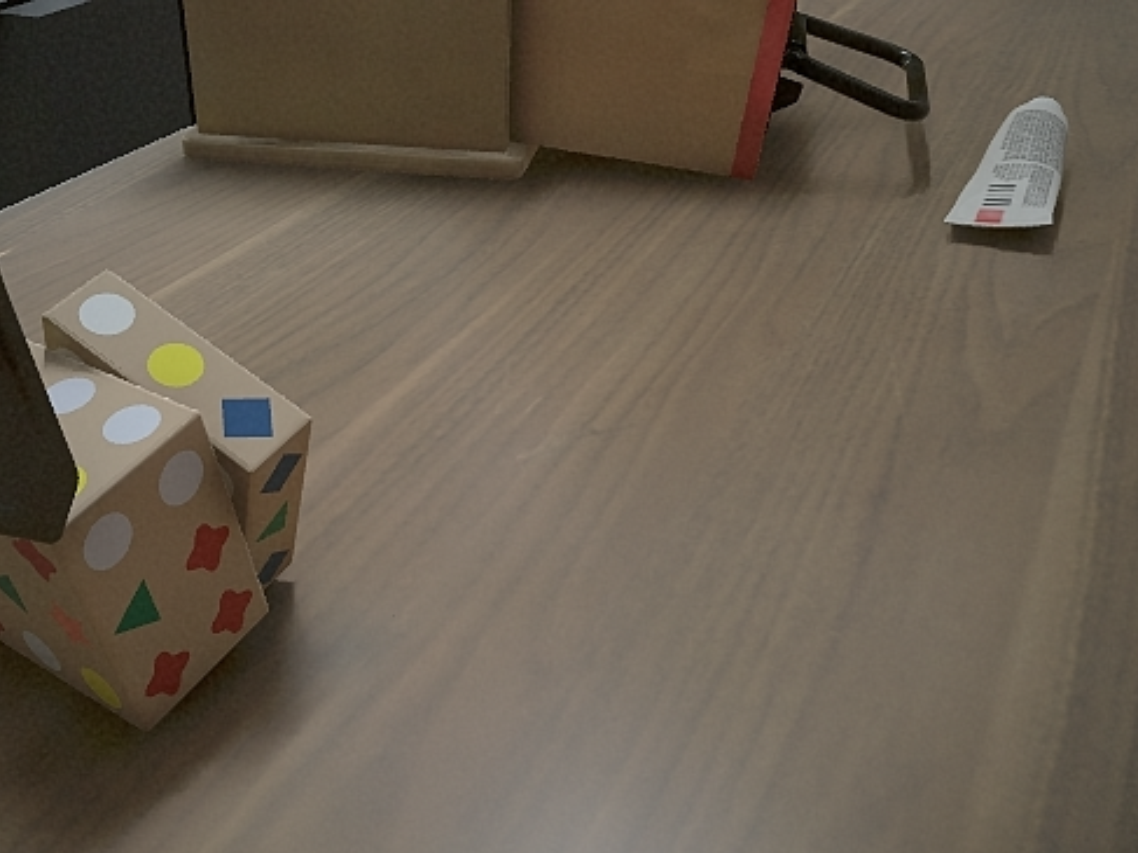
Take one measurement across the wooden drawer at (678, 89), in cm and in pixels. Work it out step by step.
Real size ≈ 16.9 cm
Endpoints: (509, 89), (927, 89)
Apparent size = 927 − 509 = 418 px
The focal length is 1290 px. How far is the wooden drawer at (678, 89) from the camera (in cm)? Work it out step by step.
Depth = focal length × real size ÷ apparent size = 1290 × 16.9 ÷ 418 = 52.2 cm
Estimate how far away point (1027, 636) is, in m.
0.276
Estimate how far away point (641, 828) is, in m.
0.233
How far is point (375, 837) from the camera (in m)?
0.232
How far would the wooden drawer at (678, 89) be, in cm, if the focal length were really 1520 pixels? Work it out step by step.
Depth = focal length × real size ÷ apparent size = 1520 × 16.9 ÷ 418 = 61.5 cm
